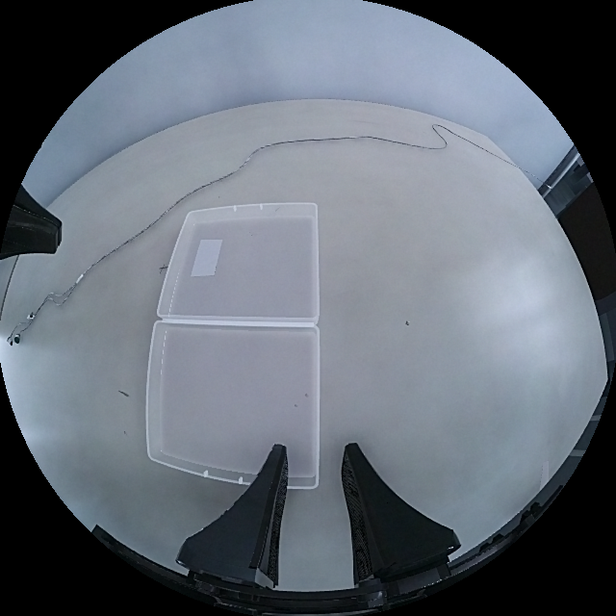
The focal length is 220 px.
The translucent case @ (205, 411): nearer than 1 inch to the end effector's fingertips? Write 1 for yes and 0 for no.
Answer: 0
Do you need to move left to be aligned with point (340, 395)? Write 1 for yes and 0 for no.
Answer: 0
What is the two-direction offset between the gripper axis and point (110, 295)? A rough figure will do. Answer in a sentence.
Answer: Shift 7 inches left and 3 inches up.
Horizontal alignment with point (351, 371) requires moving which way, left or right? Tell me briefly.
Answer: Right, judging by the image.
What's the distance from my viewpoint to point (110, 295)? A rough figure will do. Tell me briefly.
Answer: 5 inches.
